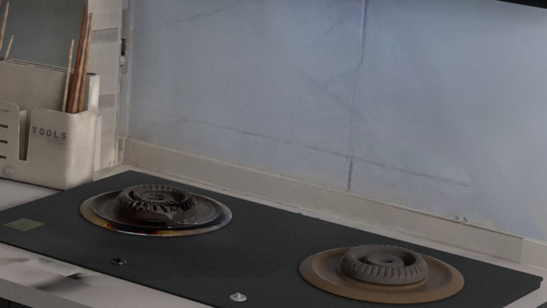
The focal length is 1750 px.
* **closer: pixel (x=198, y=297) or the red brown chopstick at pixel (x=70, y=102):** pixel (x=198, y=297)
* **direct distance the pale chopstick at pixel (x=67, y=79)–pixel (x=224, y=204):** 1.0 ft
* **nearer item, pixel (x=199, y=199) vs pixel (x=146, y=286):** pixel (x=146, y=286)
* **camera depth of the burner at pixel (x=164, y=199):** 8.5 ft
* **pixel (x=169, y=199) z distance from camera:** 8.5 ft
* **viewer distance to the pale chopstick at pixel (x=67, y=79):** 8.9 ft
